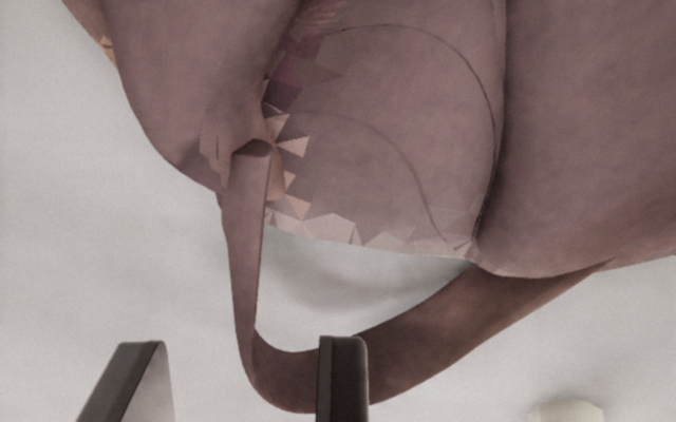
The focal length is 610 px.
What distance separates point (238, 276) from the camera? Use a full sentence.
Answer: Relative to the camera, point (238, 276) sits at a depth of 4 inches.
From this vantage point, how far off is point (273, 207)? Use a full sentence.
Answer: Point (273, 207) lies at roughly 5 inches from the camera.
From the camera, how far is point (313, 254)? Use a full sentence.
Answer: The distance from the camera to point (313, 254) is 6 inches.
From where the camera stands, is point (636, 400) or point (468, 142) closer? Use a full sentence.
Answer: Of point (636, 400) and point (468, 142), the shallower in depth is point (468, 142).
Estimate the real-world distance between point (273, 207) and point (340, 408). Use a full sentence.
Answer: From point (273, 207) to point (340, 408) it is 2 inches.
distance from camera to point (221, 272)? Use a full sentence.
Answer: The depth of point (221, 272) is 6 inches.
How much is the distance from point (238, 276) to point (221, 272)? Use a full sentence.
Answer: The straight-line distance between point (238, 276) and point (221, 272) is 2 inches.
